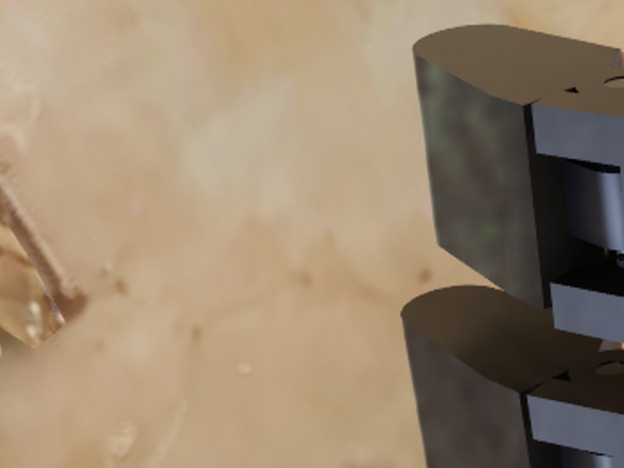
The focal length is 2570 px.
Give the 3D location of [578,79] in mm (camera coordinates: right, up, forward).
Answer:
(31, 18, 302)

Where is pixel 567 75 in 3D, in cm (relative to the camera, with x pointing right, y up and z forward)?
(3.0, 1.9, 30.4)

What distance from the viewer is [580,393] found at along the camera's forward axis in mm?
305

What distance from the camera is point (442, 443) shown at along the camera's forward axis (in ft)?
1.10

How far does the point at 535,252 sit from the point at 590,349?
2.1 cm

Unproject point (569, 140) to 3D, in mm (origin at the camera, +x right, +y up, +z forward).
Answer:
(29, 11, 291)

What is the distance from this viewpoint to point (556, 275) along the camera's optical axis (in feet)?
1.00

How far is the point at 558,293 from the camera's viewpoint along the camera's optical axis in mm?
300

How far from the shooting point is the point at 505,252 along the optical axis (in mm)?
309

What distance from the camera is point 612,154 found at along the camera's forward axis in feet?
0.94

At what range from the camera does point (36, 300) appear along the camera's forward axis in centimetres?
45.5

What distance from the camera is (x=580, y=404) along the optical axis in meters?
0.30

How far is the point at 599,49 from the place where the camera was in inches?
12.26
